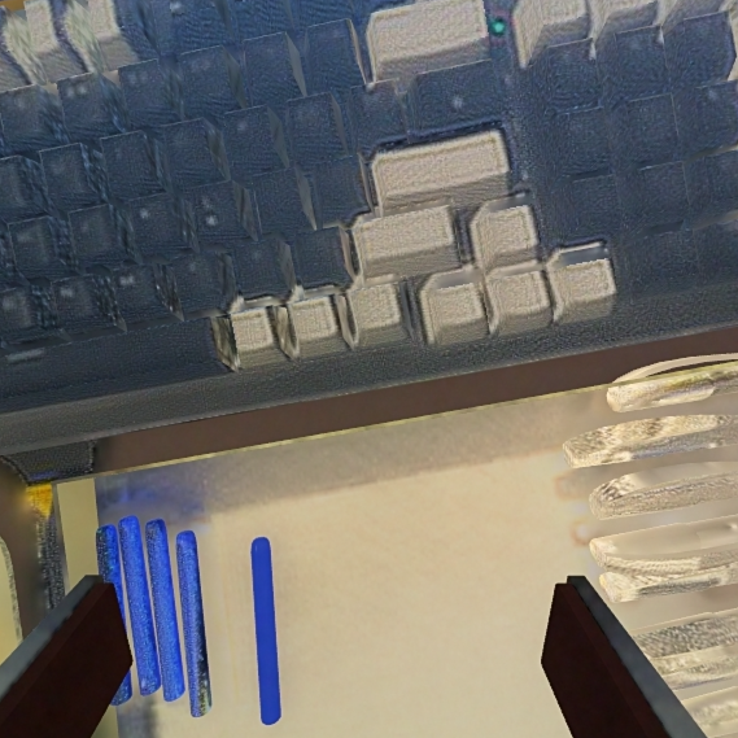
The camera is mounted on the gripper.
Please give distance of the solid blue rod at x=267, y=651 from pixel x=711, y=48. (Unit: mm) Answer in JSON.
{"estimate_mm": 221}
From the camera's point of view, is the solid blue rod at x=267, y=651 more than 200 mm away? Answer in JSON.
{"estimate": false}
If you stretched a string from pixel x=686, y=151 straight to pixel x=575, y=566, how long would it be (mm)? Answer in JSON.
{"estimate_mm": 131}
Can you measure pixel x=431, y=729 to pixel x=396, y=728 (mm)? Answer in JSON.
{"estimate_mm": 11}
